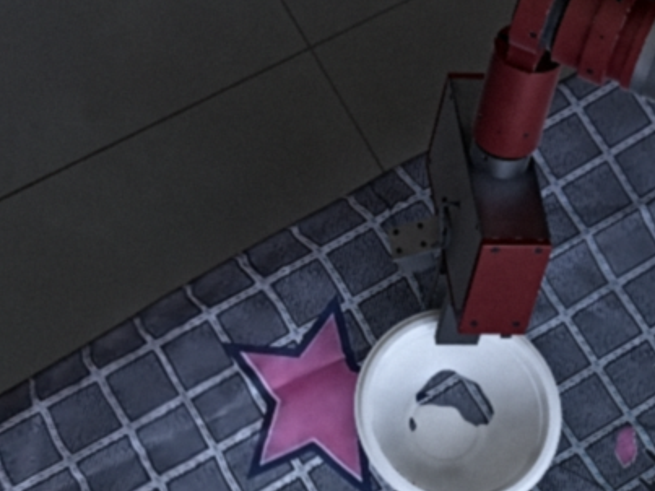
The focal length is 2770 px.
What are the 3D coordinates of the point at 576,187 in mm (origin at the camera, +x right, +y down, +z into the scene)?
(172, -40, 1919)

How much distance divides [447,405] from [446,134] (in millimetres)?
201

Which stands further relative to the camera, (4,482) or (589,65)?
(4,482)

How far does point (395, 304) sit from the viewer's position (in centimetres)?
186.5

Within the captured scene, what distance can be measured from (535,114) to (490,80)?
0.114 feet

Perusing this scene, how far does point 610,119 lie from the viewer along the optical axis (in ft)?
6.345

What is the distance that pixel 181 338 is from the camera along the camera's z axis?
6.004 ft

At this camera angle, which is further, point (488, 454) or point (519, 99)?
point (488, 454)

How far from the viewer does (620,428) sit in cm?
188.0

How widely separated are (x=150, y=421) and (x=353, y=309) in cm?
15.9

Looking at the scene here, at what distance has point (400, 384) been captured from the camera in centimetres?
185.4

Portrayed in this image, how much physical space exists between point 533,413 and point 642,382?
9.7cm

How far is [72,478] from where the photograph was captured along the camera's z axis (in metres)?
1.795

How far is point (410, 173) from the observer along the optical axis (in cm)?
190.1

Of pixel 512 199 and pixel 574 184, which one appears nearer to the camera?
pixel 512 199

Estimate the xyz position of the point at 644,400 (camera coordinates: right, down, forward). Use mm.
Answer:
(215, 105, 1890)

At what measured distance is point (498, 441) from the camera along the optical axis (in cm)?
185.6
